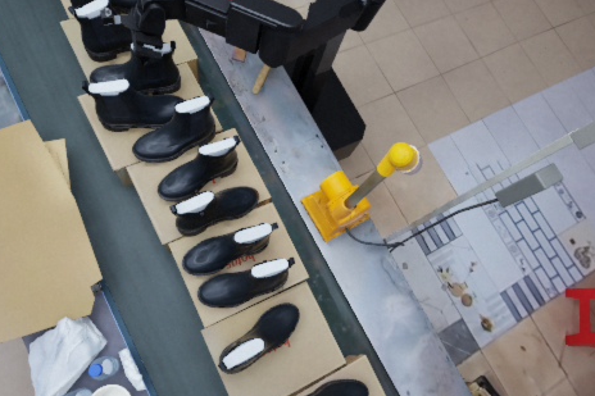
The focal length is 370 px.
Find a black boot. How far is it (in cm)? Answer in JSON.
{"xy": [243, 198], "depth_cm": 104.8}
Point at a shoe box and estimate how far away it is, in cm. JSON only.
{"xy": [287, 368], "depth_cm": 100.5}
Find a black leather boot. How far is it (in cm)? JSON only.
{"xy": [118, 105], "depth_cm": 98.1}
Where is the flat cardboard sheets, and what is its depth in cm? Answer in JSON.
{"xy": [23, 263], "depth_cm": 98.0}
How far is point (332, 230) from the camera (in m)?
1.182
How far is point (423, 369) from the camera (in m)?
1.204
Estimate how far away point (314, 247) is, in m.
1.243
